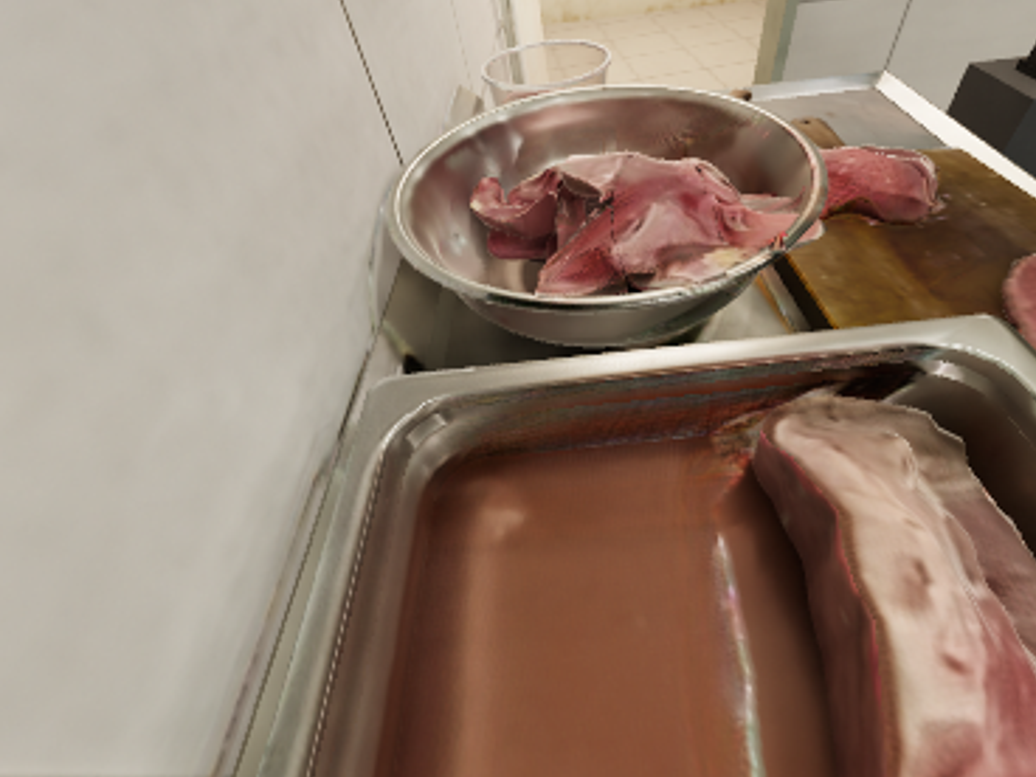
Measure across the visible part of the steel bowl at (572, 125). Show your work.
Real span ≈ 30.3 cm
Edges: (386, 215), (819, 215)
Span in pixels = 819 − 386 = 433 px
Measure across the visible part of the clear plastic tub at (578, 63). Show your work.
Real span ≈ 15.0 cm
Edges: (484, 81), (610, 54)
Span in pixels = √((610 − 484)² + (81 − 54)²) = 129 px
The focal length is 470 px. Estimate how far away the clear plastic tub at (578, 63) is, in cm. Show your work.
Depth = focal length × real span / span in pixels = 470 × 15.0 / 129 = 54.7 cm
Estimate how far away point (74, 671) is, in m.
0.140
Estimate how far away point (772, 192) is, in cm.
38.8
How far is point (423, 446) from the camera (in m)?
0.241
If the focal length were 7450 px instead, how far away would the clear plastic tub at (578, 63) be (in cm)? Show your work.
Depth = focal length × real span / span in pixels = 7450 × 15.0 / 129 = 866.3 cm
